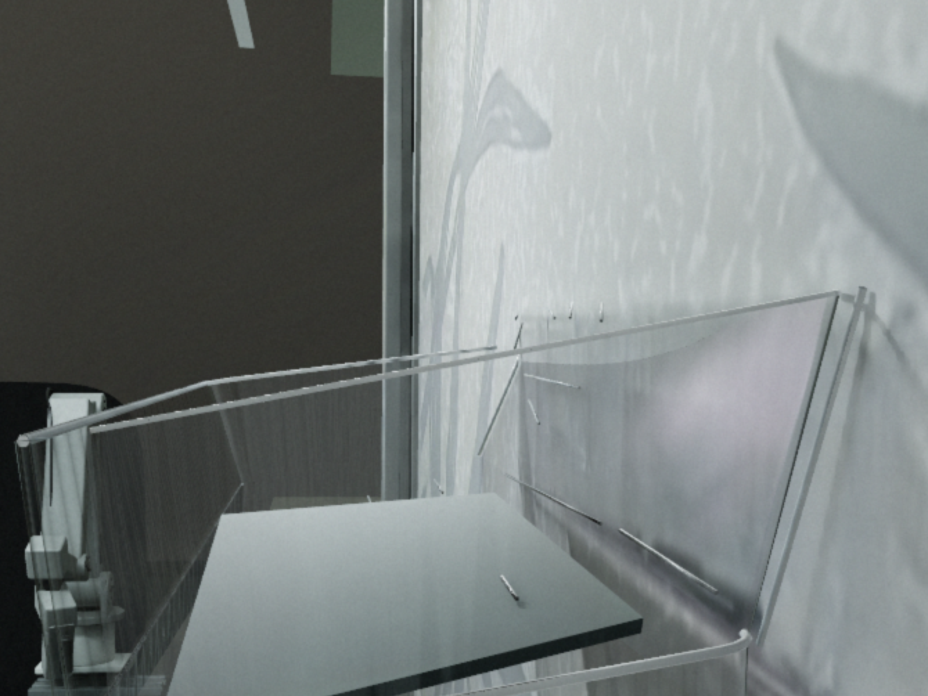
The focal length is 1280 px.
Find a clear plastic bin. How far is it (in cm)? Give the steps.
Pixel: (171, 588)
Edges: (37, 597), (779, 519)
Size in the image = √((779 − 37)² + (597 − 519)²) = 746 px
Real size ≈ 12.1 cm
Distance from the camera = focal length × real size / size in the image = 1280 × 12.1 / 746 = 20.8 cm
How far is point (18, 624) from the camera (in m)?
2.127
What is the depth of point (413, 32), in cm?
88.8
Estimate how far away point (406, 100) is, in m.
0.892
